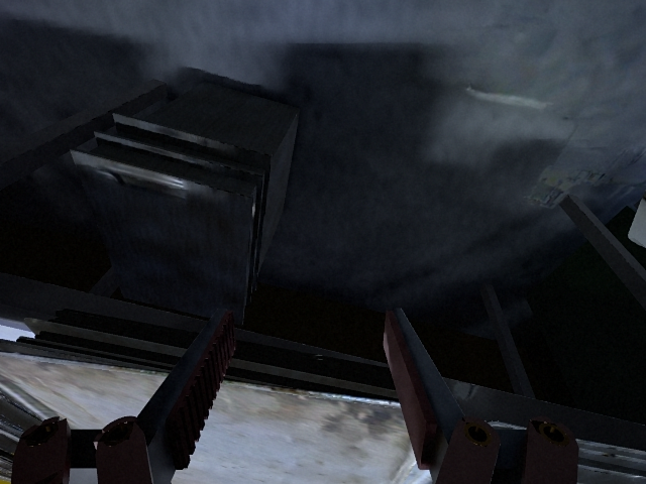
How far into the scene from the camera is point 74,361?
0.592 ft

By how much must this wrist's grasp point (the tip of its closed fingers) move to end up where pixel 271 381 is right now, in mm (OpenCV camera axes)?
(-35, 74, 94)

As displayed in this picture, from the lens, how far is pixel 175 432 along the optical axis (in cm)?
8.5

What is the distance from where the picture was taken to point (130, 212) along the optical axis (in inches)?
23.30

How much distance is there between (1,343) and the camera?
207mm

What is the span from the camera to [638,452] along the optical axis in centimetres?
28.2

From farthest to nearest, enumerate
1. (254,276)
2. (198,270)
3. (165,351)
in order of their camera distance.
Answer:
(254,276) > (198,270) > (165,351)

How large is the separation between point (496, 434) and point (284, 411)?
6.02 inches

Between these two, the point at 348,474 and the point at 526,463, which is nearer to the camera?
the point at 526,463

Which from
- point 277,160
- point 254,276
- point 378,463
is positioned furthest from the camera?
point 254,276

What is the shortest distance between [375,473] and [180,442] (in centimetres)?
23.2

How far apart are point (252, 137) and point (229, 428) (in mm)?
636

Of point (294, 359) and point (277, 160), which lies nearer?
point (294, 359)

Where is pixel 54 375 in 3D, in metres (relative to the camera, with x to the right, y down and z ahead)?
(-0.186, 0.092, 0.209)

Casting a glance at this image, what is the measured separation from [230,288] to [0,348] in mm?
503

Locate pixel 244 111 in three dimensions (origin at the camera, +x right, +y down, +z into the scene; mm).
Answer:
(-212, -355, 821)

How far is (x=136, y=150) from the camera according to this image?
57.1 cm

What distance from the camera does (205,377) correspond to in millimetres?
104

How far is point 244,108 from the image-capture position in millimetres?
835

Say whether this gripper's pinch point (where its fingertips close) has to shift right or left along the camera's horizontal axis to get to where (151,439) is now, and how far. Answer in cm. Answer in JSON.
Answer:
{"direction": "left", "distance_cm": 3.7}

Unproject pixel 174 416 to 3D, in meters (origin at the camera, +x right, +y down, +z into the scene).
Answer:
(-0.041, 0.049, 0.084)

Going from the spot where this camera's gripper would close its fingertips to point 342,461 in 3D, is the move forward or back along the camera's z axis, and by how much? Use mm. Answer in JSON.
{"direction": "forward", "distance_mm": 98}

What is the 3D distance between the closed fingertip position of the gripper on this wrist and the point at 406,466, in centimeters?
16.1

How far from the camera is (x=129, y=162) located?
1.725 feet

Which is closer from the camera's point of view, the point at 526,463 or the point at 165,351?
the point at 526,463

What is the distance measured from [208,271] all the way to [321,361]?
1.633 feet

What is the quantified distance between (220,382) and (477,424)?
0.300ft
